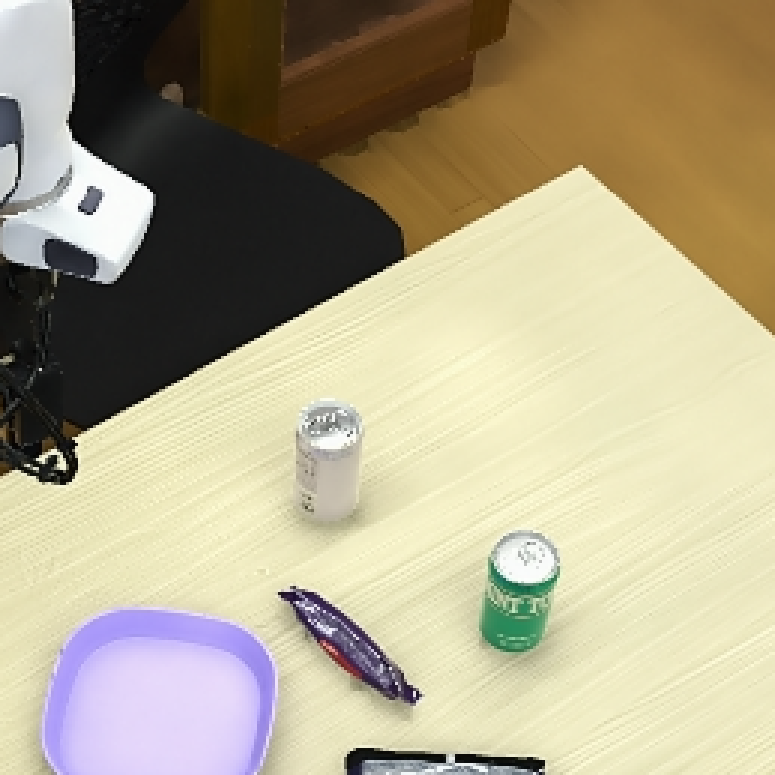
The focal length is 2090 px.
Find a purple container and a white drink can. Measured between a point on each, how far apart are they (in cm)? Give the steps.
Purple container: at (142, 734), depth ≈ 168.6 cm
White drink can: at (333, 498), depth ≈ 178.0 cm
Difference across the image ≈ 25.0 cm
Depth difference = 178.0 - 168.6 = 9.4 cm
Total distance = √(difference across the image² + depth difference²) = √(25.0² + 9.4²) = 26.7 cm
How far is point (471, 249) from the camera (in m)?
2.002
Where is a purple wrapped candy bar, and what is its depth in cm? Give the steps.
Pixel: (351, 644)
Opposite edges: (289, 586), (405, 703)
Size in pixels = √((405 - 289)² + (703 - 586)²) = 165 px
Physical size ≈ 14.2 cm
Distance = focal length × physical size / size in pixels = 2090 × 14.2 / 165 = 179.9 cm
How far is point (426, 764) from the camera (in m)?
1.656
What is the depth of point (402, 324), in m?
1.946
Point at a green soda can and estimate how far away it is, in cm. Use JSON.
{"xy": [528, 611], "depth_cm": 168.3}
